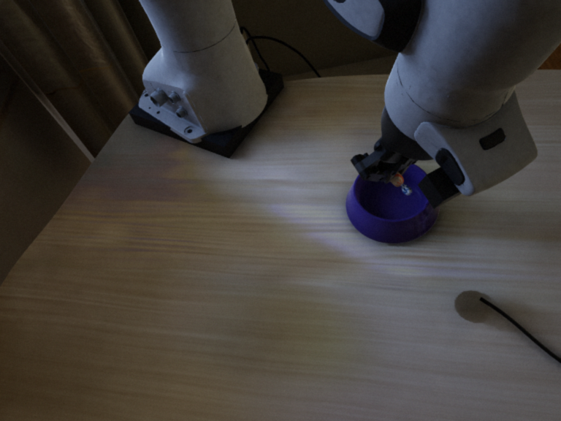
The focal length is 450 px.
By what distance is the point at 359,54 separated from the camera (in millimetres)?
1243

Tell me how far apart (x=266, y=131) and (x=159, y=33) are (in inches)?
8.45

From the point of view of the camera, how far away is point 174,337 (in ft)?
1.80

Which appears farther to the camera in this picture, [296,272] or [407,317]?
[296,272]

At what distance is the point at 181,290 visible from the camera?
582 mm

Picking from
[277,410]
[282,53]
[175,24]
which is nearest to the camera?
[277,410]

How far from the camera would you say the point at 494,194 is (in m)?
0.58

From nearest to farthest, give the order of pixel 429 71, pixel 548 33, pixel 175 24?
pixel 548 33 → pixel 429 71 → pixel 175 24

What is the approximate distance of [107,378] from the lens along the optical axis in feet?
1.75

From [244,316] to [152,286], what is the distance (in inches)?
5.36

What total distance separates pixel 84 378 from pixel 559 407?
51.9 centimetres

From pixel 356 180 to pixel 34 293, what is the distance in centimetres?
46.6

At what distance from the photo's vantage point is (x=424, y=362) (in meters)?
0.48

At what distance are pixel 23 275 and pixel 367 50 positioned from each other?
39.46 inches

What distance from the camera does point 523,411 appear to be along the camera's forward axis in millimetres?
442

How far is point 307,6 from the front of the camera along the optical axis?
111.3 cm

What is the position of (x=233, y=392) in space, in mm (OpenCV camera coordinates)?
(-53, 202, 500)

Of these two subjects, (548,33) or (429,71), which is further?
(429,71)

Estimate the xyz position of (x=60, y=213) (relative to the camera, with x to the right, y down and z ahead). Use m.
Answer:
(-0.341, 0.004, 0.694)

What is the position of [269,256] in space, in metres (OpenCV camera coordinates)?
(-0.014, 0.060, 0.588)

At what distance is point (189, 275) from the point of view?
592mm

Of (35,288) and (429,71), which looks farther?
(35,288)

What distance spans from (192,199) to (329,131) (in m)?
0.23
